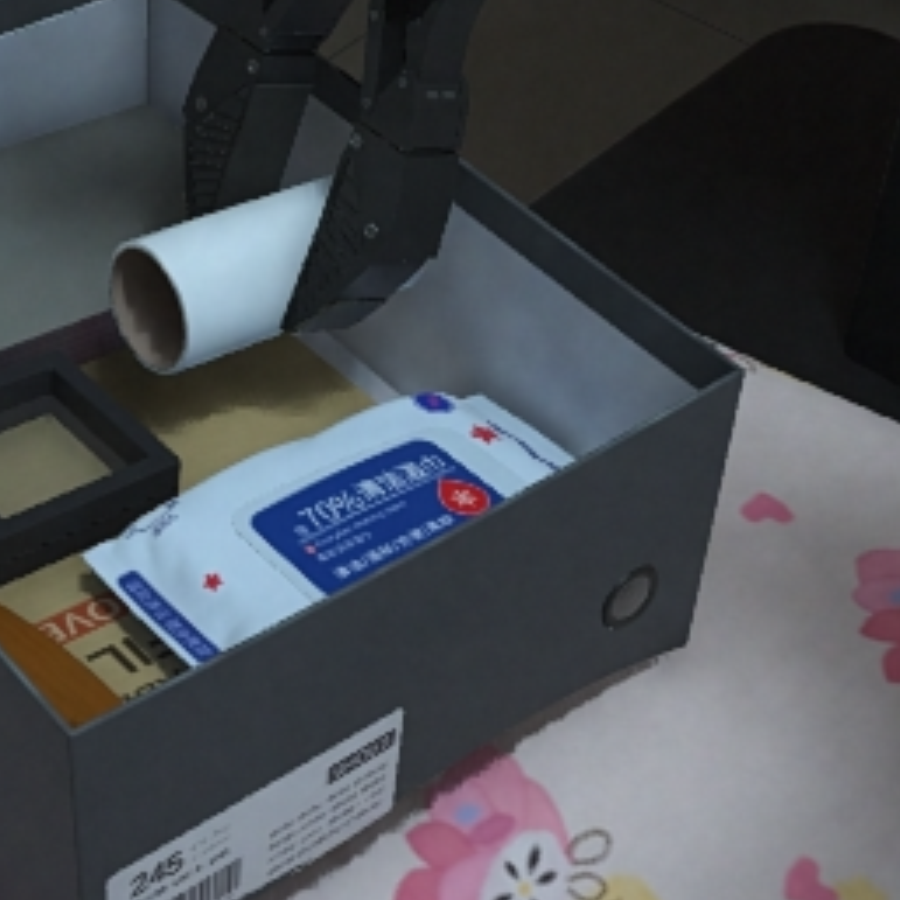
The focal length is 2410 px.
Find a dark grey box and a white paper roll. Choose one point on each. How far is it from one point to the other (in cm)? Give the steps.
Dark grey box: at (523, 600), depth ≈ 69.2 cm
White paper roll: at (222, 288), depth ≈ 74.8 cm
Gap in the image plane ≈ 12.8 cm
Depth gap = 74.8 - 69.2 = 5.6 cm
Total distance = √(gap in the image plane² + depth gap²) = √(12.8² + 5.6²) = 14.0 cm
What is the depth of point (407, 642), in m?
0.661
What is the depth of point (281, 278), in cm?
76.1
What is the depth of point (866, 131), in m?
1.515
